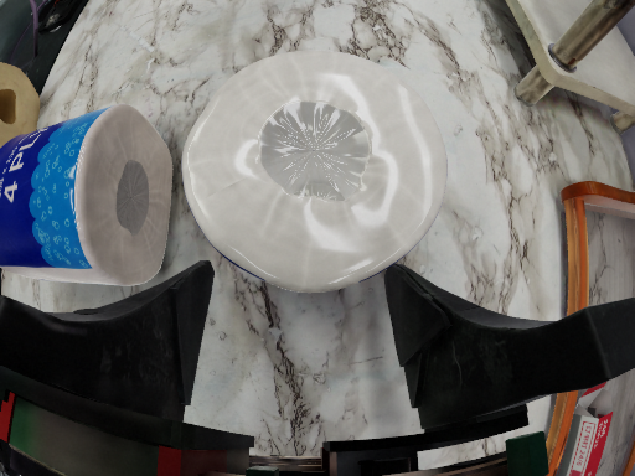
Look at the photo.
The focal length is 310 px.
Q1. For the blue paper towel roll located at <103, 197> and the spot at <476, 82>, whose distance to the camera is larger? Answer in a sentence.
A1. Of the blue paper towel roll located at <103, 197> and the spot at <476, 82>, the more distant from the viewpoint is the spot at <476, 82>.

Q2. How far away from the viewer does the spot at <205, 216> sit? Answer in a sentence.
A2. From the viewpoint of this photo, the spot at <205, 216> is 10.6 cm away.

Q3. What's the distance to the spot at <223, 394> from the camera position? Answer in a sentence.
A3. The spot at <223, 394> lies at roughly 19.1 cm from the camera.

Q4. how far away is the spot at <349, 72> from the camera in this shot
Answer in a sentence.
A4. The depth at the spot at <349, 72> is 11.8 cm.

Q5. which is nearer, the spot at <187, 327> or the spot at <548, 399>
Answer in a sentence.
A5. From the camera's viewpoint, the closer of the spot at <187, 327> and the spot at <548, 399> is the spot at <187, 327>.

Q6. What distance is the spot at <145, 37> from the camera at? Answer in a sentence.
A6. Looking through the camera, the spot at <145, 37> is about 24.8 cm away.

